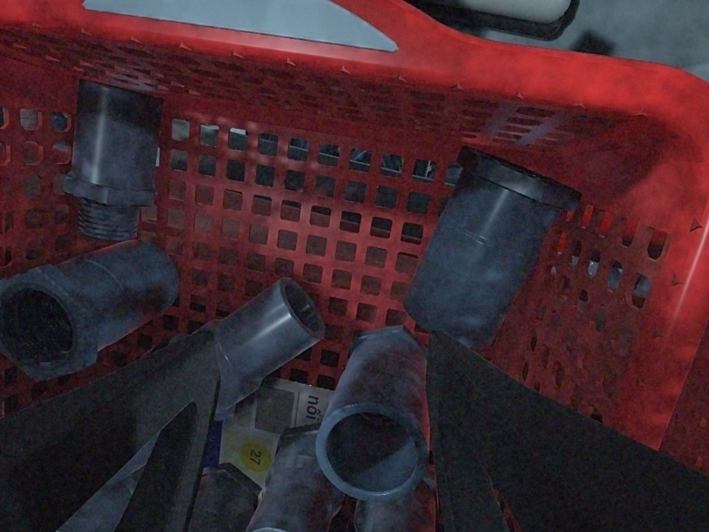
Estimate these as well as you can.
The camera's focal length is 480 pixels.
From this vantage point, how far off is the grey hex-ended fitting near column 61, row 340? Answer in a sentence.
By my estimate, the grey hex-ended fitting near column 61, row 340 is 6.6 inches from the camera.

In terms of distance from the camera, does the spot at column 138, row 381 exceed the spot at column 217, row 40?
No.

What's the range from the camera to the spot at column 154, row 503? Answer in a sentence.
From where the picture was taken, the spot at column 154, row 503 is about 3.1 inches away.

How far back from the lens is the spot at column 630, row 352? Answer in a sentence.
The depth of the spot at column 630, row 352 is 4.3 inches.

